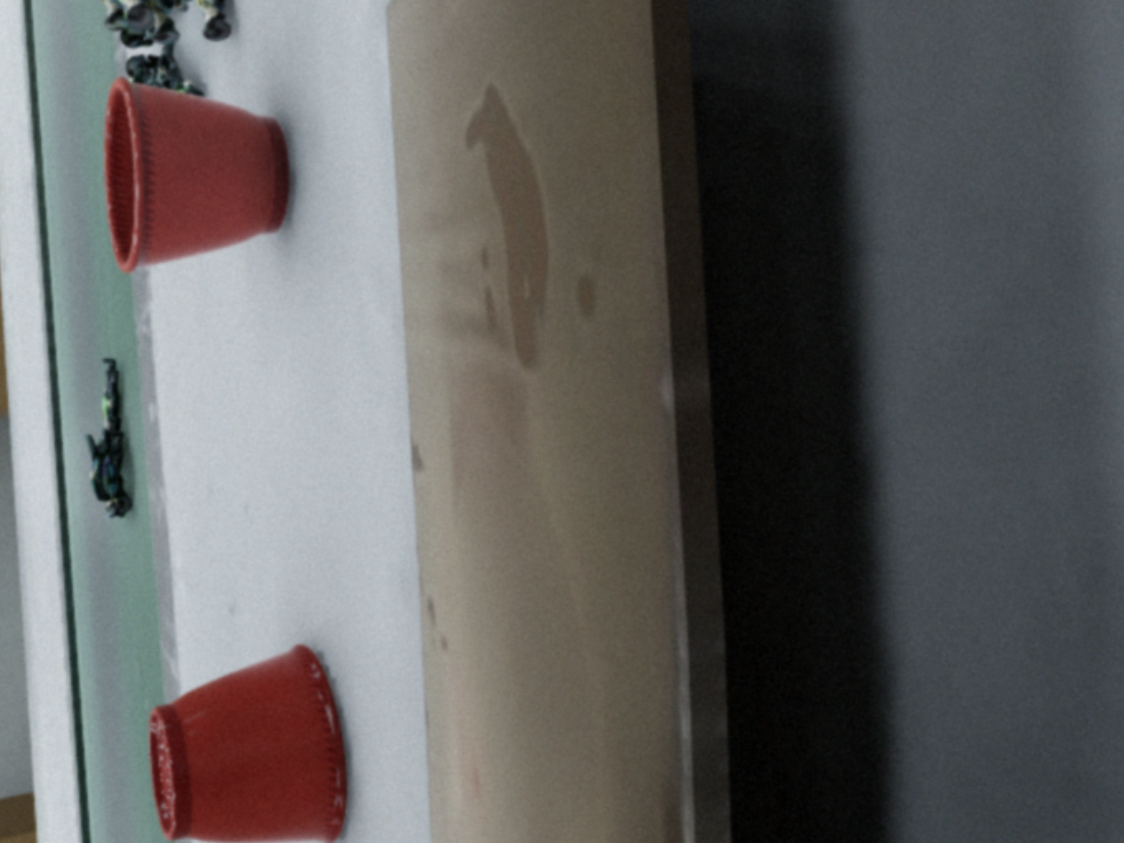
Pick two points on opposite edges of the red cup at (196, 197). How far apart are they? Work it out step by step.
True span ≈ 3.1 cm
Opposite edges: (196, 96), (196, 255)
Span in the image = 255 − 96 = 159 px
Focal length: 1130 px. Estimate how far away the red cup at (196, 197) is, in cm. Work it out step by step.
Depth = focal length × true span ÷ span in the image = 1130 × 3.1 ÷ 159 = 22.0 cm
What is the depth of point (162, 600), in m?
0.39
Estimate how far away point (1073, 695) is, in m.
0.08
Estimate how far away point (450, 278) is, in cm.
13.9
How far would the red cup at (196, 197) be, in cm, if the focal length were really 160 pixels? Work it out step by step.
Depth = focal length × true span ÷ span in the image = 160 × 3.1 ÷ 159 = 3.1 cm
